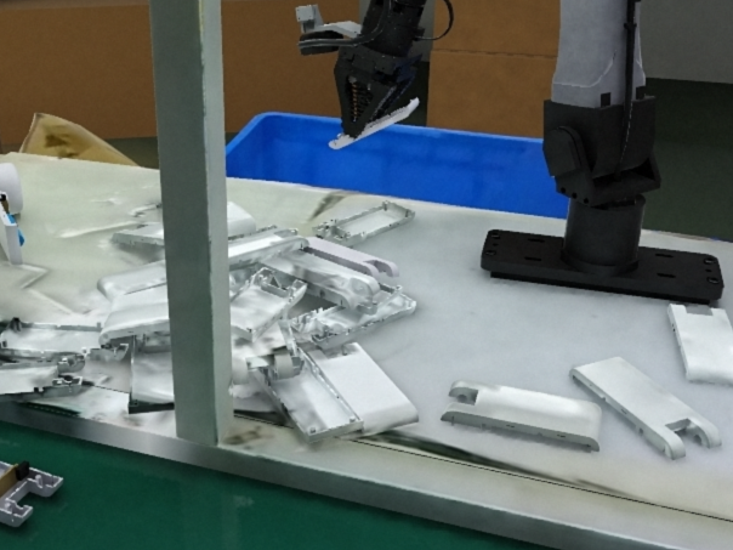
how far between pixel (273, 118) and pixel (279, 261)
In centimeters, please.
63.0 cm
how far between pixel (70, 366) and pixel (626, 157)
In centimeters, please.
48.4 cm
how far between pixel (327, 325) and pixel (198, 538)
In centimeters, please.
22.6 cm
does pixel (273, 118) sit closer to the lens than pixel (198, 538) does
No
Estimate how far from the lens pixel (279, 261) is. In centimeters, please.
80.0 cm
